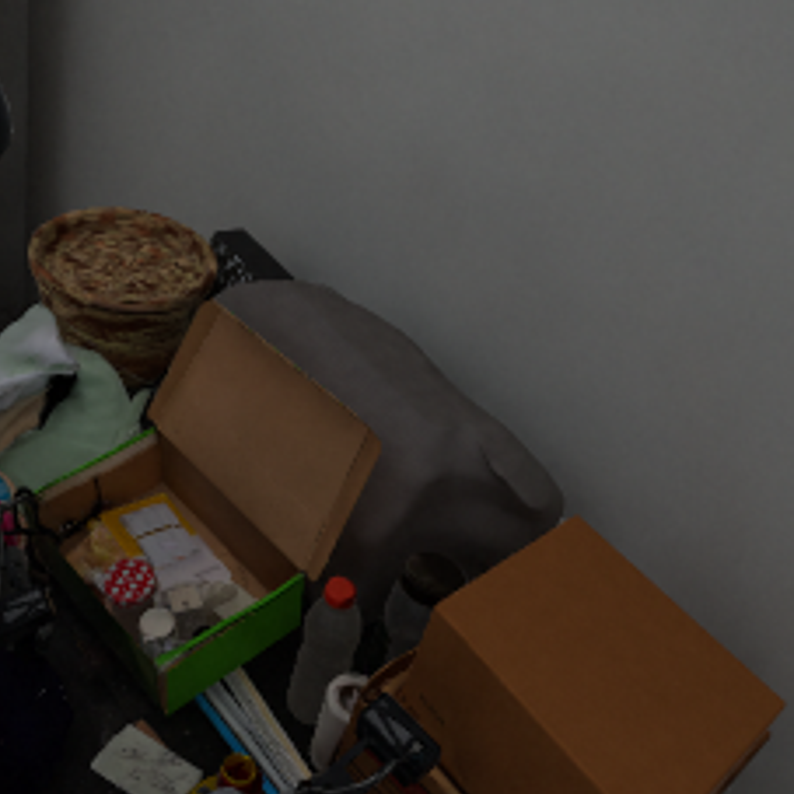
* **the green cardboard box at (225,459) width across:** 38.4 cm
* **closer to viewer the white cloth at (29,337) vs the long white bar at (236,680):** The long white bar
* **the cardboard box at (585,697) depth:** 80.8 cm
